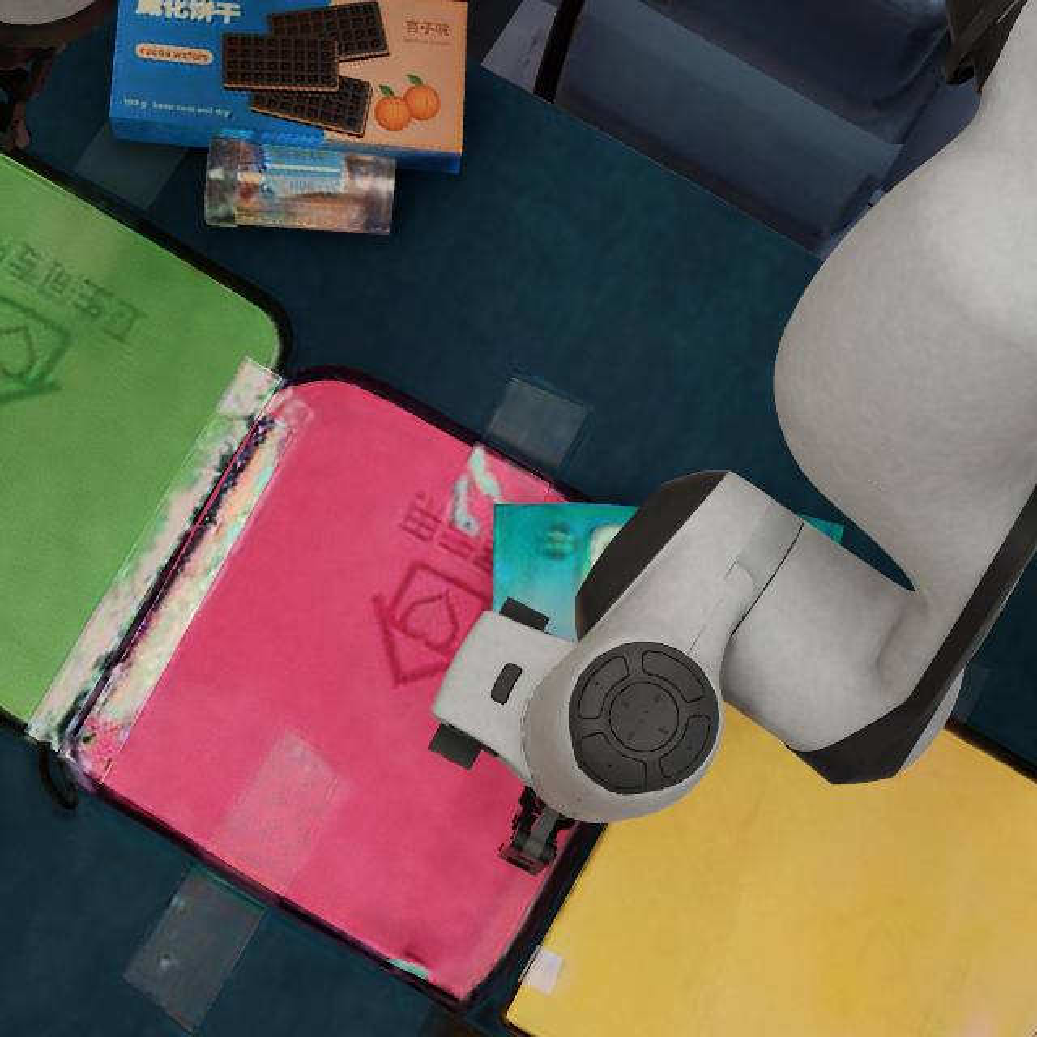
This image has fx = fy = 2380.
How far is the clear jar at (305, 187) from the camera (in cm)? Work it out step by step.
Physical size ≈ 9.4 cm
Opposite edges: (236, 182), (393, 194)
Apparent size = √((393 − 236)² + (194 − 182)²) = 157 px
Distance from the camera = focal length × physical size ÷ apparent size = 2380 × 9.4 ÷ 157 = 142.5 cm
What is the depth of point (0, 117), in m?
1.092
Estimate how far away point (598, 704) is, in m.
1.085
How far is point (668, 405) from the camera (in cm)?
147.4
